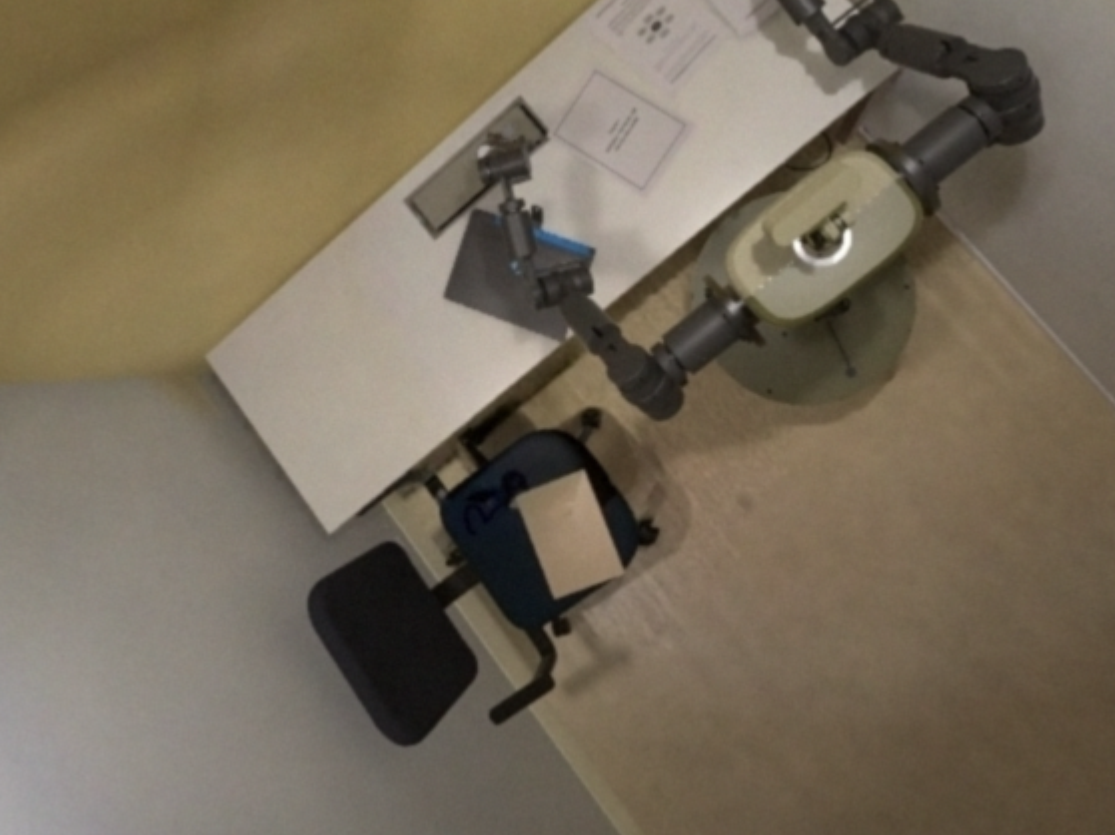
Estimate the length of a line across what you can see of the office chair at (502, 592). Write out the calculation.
Actual span: about 65.9 cm
Opposite edges: (420, 469), (553, 668)
Apparent span = sqrt((553 - 420)^2 + (668 - 469)^2) = 239 px
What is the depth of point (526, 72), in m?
2.11
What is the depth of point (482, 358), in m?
2.13
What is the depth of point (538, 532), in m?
2.31
